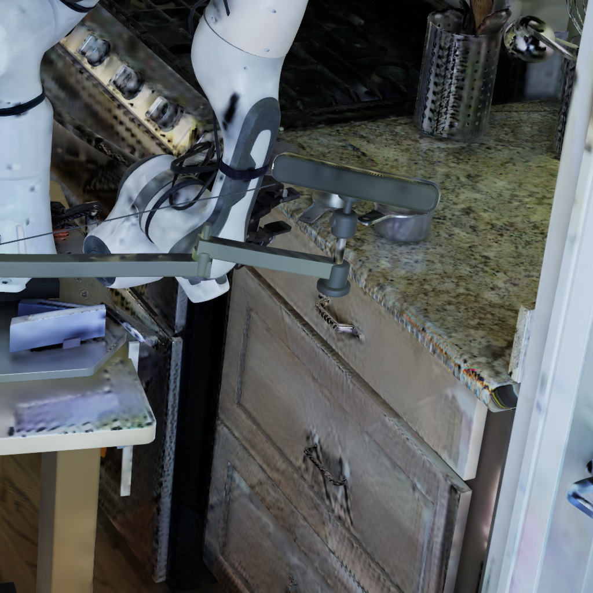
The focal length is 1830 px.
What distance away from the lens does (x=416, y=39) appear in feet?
10.616

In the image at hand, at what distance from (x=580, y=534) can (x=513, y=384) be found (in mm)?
202

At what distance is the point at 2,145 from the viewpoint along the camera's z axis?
7.483 ft

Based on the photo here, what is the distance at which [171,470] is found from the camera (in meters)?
3.099

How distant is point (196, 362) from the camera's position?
3008 mm

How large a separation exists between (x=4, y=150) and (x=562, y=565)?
33.85 inches

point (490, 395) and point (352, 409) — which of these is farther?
point (352, 409)

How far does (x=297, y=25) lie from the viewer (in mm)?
2151

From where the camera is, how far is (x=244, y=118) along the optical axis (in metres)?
2.166

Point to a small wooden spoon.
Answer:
[497,21]

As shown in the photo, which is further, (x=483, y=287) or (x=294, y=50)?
(x=294, y=50)

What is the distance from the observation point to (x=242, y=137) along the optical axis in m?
2.173

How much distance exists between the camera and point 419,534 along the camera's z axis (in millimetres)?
2500

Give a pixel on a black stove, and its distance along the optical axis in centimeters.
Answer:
(293, 116), 287.1 centimeters

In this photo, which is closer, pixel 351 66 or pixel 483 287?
pixel 483 287

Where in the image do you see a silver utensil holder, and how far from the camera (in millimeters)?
[449,38], 2821 millimeters

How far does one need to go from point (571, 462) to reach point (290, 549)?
79.1 cm

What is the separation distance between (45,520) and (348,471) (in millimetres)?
474

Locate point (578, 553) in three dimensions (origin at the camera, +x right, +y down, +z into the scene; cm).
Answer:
(33.9, 30.9, 219.8)

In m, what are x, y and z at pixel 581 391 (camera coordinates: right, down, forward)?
(0.334, 0.111, 2.144)
